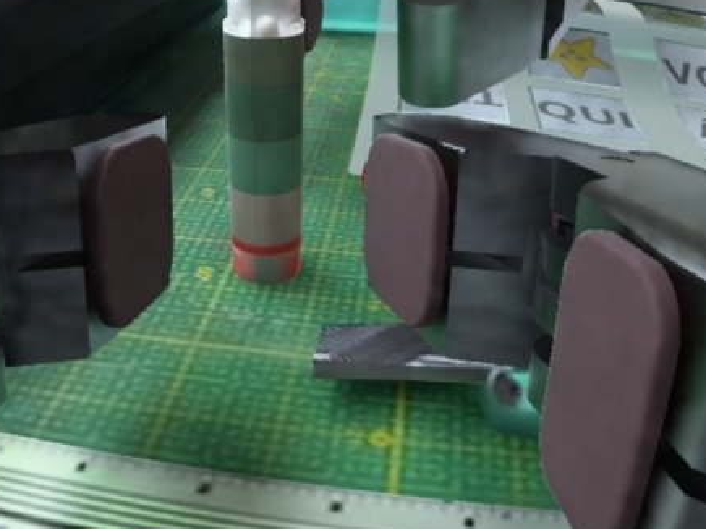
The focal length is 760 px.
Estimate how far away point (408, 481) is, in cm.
14.5
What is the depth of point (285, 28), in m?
0.168
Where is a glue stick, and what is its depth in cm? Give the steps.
Pixel: (269, 193)
Edges: (227, 119), (302, 119)
Span in pixels = 302 - 227 = 75 px
True span ~ 1.9 cm
Depth = focal length * true span / span in pixels = 760 * 1.9 / 75 = 19.3 cm
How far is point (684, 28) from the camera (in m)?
0.373
